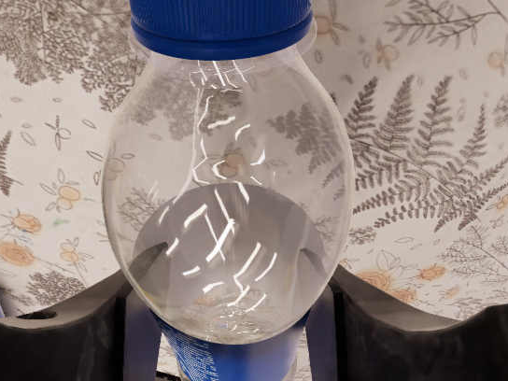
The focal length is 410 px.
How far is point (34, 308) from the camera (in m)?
0.32
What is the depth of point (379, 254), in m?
0.26
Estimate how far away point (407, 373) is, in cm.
6.1
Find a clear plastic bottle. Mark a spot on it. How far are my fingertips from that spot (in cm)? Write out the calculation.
Where the fingertips would meet: pixel (230, 238), depth ≈ 14.8 cm
Clear plastic bottle: pixel (192, 229), depth ≈ 6.9 cm
Ahead = object depth − fingertip depth = 6.9 − 14.8 = -7.9 cm
Right of the fingertips ≈ -0.7 cm
Down from the fingertips ≈ -0.3 cm
Total distance = √(ahead² + right² + down²) = √((-7.9)² + (-0.7)² + (-0.3)²) = 7.9 cm
